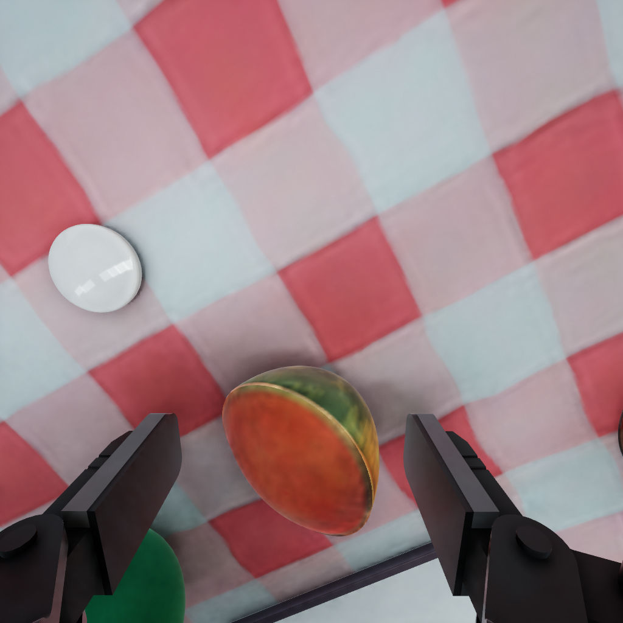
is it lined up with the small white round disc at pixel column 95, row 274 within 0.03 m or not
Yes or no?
No

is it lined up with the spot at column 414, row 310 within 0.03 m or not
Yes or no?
No

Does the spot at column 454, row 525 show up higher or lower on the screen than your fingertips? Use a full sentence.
The spot at column 454, row 525 is lower in the 2D image.

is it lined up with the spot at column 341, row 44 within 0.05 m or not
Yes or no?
No

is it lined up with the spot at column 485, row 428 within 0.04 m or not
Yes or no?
No

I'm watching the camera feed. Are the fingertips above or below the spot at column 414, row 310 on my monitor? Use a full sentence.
The fingertips appear below the spot at column 414, row 310 in the photo.

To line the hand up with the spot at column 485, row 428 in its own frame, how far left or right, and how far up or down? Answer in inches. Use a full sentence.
To line the gripper up with the spot at column 485, row 428 in its own frame, it should move 3.0 in right and 0.5 in down.

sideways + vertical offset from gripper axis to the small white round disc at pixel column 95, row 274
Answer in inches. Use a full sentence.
The alignment correction needed for the small white round disc at pixel column 95, row 274 in the gripper frame is 2.5 in left and 2.0 in up.

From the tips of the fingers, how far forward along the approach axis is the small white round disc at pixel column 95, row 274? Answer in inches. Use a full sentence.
Ignoring sideways offset, the small white round disc at pixel column 95, row 274 is ahead of the fingertips along the gripper's axis by 0.5 in.

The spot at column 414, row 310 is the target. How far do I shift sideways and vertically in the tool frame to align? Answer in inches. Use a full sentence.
In gripper coordinates, pointing the fingers straight at the spot at column 414, row 310 calls for a shift of 1.7 in right and 1.4 in up.

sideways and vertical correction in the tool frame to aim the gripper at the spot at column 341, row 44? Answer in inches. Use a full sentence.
To center the spot at column 341, row 44 on the tool axis, the gripper moves 0.6 in right and 4.6 in up.

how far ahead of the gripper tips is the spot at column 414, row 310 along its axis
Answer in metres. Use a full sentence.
In the pointing direction, the distance still to close between the jaws and the spot at column 414, row 310 is 0.022 m.

